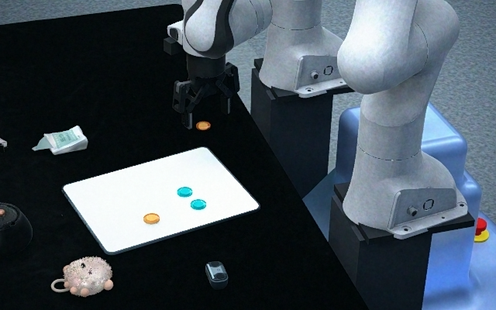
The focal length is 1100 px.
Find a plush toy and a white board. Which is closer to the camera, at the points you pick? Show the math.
Plush toy: at (80, 281), depth ≈ 177.2 cm
White board: at (139, 196), depth ≈ 201.2 cm
Compare the depths: 177.2 < 201.2
Closer: plush toy
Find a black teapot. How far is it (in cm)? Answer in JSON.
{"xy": [20, 232], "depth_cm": 186.1}
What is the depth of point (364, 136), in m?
1.88
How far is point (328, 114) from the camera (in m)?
2.39
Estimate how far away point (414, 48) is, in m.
1.75
